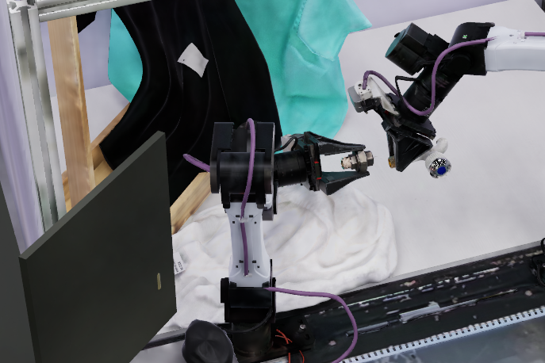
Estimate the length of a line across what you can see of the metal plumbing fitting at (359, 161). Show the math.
True size ≈ 5.5 cm
Edge pixels: (341, 165), (373, 159)
Apparent size = √((373 − 341)² + (165 − 159)²) = 33 px
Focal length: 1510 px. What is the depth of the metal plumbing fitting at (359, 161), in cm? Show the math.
Distance from the camera = focal length × true size ÷ apparent size = 1510 × 5.5 ÷ 33 = 251.7 cm
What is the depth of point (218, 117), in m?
2.717
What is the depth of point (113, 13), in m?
2.871
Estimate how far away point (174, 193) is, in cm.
276.2
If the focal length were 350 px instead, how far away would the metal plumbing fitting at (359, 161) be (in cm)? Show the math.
Distance from the camera = focal length × true size ÷ apparent size = 350 × 5.5 ÷ 33 = 58.3 cm
